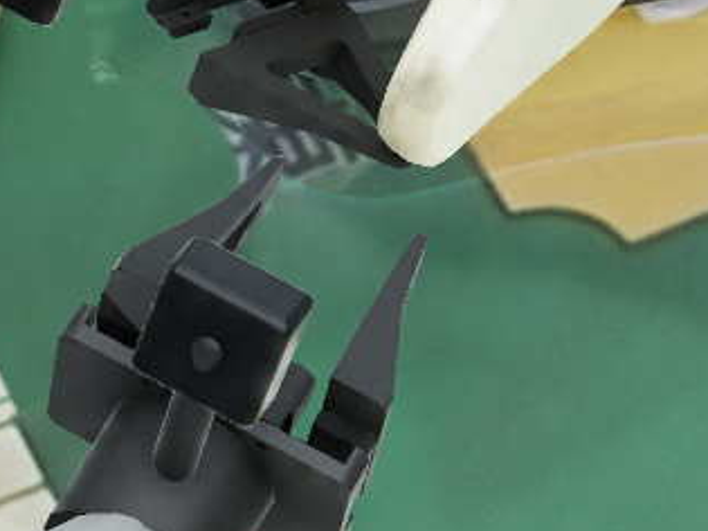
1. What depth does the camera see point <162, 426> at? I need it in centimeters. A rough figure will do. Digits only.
162
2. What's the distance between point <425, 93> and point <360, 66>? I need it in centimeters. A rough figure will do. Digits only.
8
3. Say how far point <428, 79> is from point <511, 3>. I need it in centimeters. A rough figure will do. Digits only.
4
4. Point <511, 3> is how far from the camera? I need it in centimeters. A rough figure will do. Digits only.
171
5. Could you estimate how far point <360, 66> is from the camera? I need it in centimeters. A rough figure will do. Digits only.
179
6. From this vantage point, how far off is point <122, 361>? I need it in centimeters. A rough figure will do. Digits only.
164
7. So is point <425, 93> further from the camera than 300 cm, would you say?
Nope.
